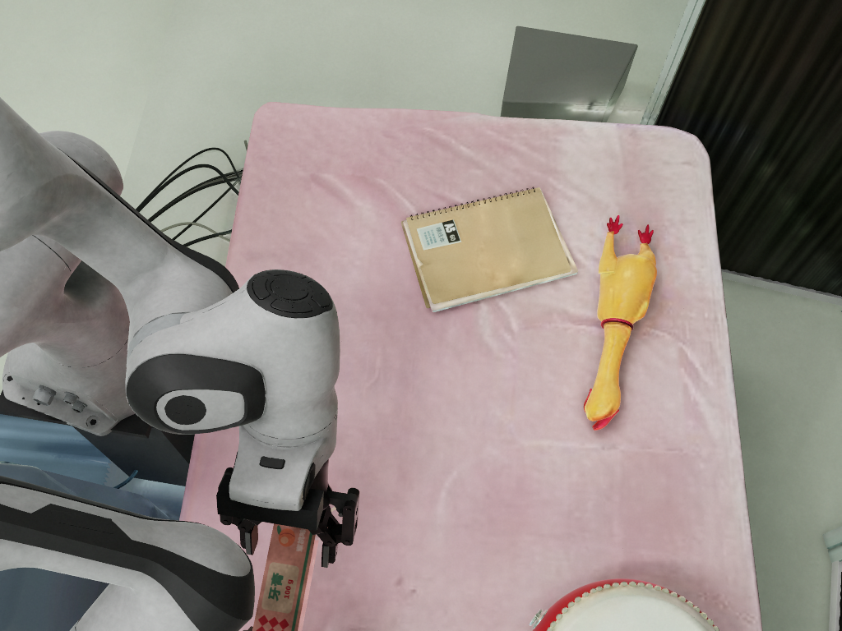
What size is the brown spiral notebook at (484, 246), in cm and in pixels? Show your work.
Actual size ≈ 21.9 cm
Opposite edges: (413, 265), (558, 227)
Apparent size = √((558 − 413)² + (265 − 227)²) = 150 px
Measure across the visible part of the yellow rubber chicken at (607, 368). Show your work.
Actual size ≈ 25.2 cm
Opposite edges: (595, 430), (631, 254)
Apparent size = √((631 − 595)² + (430 − 254)²) = 180 px
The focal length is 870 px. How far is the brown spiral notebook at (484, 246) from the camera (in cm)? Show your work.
Distance from the camera = focal length × actual size / apparent size = 870 × 21.9 / 150 = 127.0 cm
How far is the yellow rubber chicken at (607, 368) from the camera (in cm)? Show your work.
Distance from the camera = focal length × actual size / apparent size = 870 × 25.2 / 180 = 121.8 cm
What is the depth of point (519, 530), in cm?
108.3
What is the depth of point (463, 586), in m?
1.05
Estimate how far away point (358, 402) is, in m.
1.15
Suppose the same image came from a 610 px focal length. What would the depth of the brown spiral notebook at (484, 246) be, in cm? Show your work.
Distance from the camera = focal length × actual size / apparent size = 610 × 21.9 / 150 = 89.1 cm
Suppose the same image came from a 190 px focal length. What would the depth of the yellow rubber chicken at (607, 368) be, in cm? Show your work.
Distance from the camera = focal length × actual size / apparent size = 190 × 25.2 / 180 = 26.6 cm
